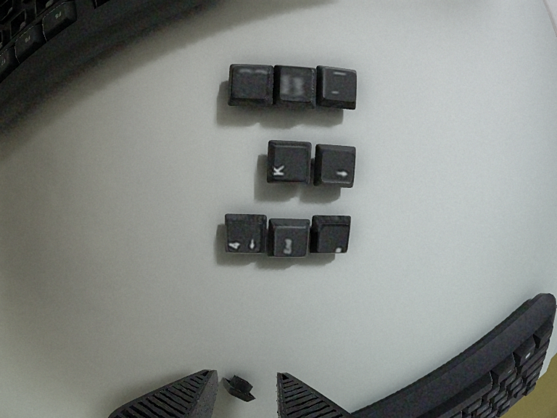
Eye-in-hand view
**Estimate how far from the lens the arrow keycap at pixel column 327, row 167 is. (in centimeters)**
Approx. 11.1 cm.

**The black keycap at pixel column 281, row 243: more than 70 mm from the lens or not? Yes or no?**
Yes.

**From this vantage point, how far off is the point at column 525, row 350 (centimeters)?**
Approx. 13.4 cm.

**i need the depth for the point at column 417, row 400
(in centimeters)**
Approx. 14.5 cm.

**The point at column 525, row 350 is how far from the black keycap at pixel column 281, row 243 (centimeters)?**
Approx. 21.0 cm.

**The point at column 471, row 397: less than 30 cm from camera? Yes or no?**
Yes.

